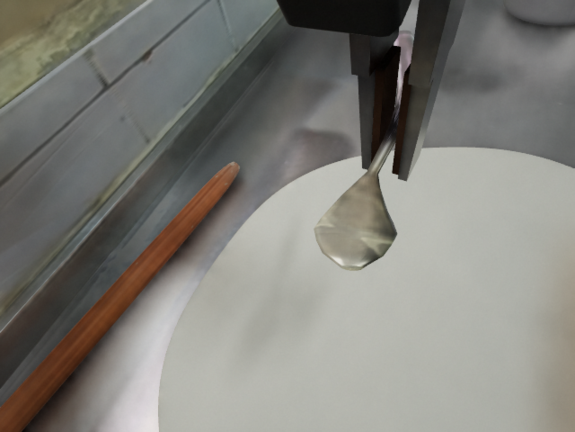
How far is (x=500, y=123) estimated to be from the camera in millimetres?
376

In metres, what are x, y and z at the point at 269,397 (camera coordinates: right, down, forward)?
(-0.013, 0.134, 0.251)

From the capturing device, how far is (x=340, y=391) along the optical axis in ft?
0.804

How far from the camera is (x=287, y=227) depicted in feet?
1.115

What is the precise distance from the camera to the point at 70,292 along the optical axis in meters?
0.329

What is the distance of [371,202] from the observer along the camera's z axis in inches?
4.79

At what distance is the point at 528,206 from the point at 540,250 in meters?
0.046

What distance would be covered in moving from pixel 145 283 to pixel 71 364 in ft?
0.273

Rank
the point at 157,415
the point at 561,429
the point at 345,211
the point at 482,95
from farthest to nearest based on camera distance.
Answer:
the point at 482,95
the point at 157,415
the point at 561,429
the point at 345,211

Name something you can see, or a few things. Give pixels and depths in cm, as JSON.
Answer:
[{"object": "long brown wooden rolling pin", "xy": [151, 261], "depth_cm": 32.0}]

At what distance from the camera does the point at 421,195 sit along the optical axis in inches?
13.16

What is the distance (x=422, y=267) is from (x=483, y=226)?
2.77 inches

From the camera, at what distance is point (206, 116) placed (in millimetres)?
439

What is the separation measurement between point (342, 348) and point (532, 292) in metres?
0.153

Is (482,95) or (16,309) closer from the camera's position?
(16,309)

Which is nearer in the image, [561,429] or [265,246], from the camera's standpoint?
[561,429]

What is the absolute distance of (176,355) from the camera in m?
0.282

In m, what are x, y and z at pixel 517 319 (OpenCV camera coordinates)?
(0.172, 0.077, 0.253)
